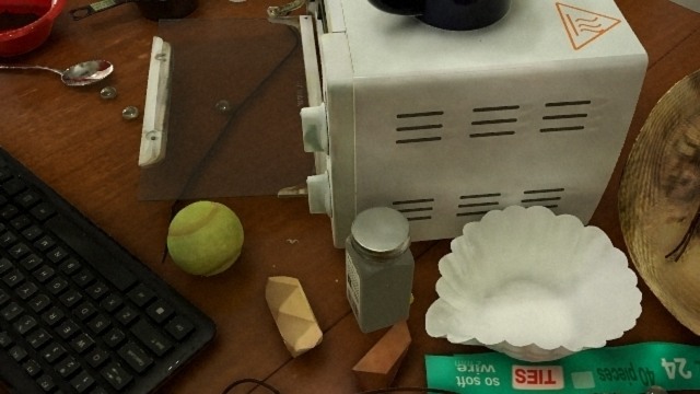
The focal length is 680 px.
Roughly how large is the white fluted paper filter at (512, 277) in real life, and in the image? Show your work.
Real span ≈ 15.7 cm
Edges: (439, 259), (641, 311)
Apparent span = √((641 - 439)² + (311 - 259)²) = 209 px
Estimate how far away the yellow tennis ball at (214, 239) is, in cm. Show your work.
Real span ≈ 6.2 cm
Edges: (167, 239), (243, 239)
Apparent span = 243 - 167 = 76 px
Distance from the camera = focal length · real span / apparent span = 680 · 6.2 / 76 = 55.5 cm
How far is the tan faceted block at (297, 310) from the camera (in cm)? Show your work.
Real span ≈ 3.0 cm
Edges: (275, 320), (309, 305)
Apparent span = √((309 - 275)² + (320 - 305)²) = 37 px
Distance from the camera = focal length · real span / apparent span = 680 · 3.0 / 37 = 55.1 cm
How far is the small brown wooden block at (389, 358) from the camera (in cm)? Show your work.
Real span ≈ 5.3 cm
Edges: (362, 387), (410, 337)
Apparent span = √((410 - 362)² + (387 - 337)²) = 69 px
Distance from the camera = focal length · real span / apparent span = 680 · 5.3 / 69 = 52.2 cm
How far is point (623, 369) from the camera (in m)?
0.523
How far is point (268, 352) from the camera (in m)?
0.545
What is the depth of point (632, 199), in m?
0.565
